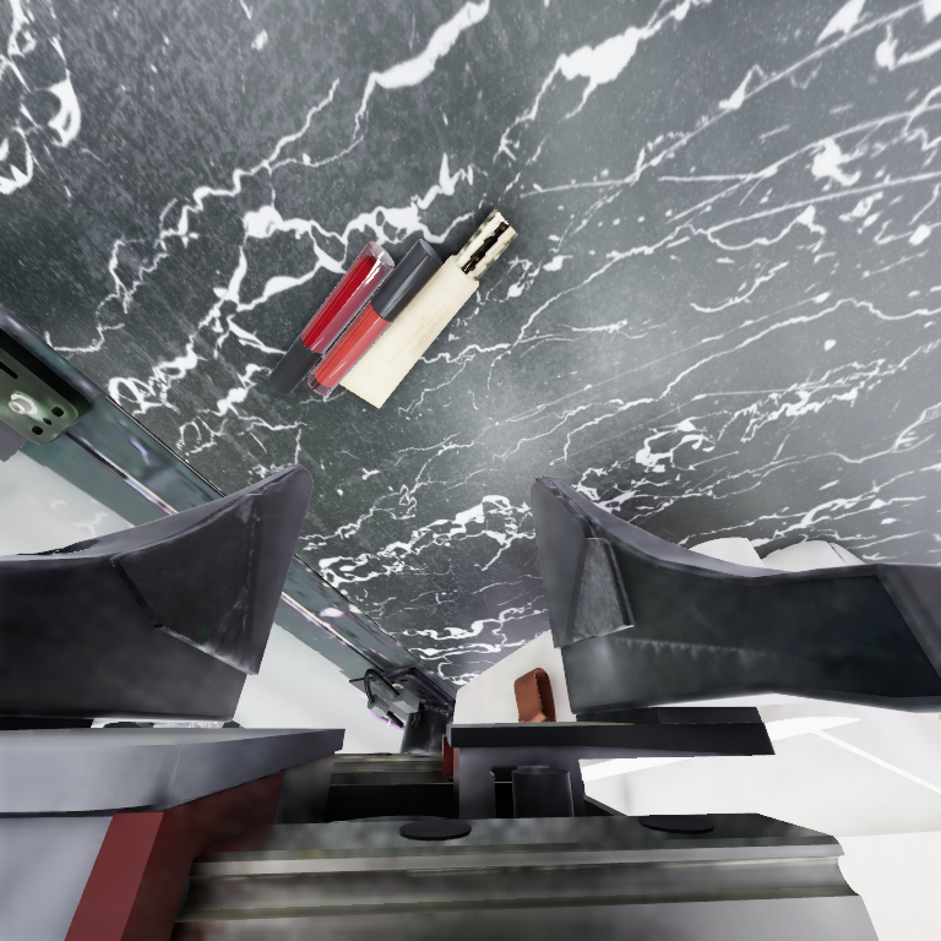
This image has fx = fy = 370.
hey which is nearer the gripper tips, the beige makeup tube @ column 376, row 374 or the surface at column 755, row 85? The beige makeup tube @ column 376, row 374.
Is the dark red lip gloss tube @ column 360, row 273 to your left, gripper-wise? Yes.
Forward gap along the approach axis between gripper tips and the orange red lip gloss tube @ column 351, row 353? 0.091 metres.
